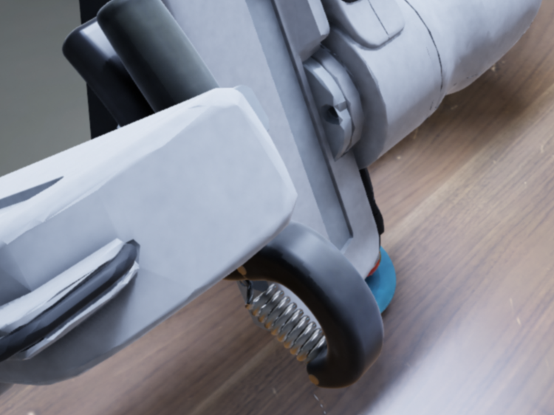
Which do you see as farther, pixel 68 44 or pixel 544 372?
pixel 544 372

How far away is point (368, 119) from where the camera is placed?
0.425 m

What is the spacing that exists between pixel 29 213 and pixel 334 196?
10.68 inches

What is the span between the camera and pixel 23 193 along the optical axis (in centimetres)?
22.6

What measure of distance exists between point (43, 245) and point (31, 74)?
206.9 centimetres

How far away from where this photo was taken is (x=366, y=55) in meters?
0.407

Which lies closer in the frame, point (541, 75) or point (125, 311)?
point (125, 311)

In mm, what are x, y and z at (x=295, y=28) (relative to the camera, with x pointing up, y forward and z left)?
(81, 400, -9)

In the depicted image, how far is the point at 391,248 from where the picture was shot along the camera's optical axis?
66.7 cm

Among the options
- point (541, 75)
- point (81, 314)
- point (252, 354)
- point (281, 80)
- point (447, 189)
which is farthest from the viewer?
point (541, 75)

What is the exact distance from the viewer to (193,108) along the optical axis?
197 millimetres

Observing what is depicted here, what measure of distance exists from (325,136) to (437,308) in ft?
0.814

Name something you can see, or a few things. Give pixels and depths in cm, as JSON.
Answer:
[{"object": "hand grip exerciser", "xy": [332, 308], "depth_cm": 29.4}]

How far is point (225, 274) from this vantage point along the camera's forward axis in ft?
0.643

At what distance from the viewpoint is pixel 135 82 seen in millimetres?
292

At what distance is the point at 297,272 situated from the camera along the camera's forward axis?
29.5 centimetres

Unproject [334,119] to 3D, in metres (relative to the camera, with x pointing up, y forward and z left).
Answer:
(0.042, 0.419, -0.027)

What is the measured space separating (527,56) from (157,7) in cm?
64.0
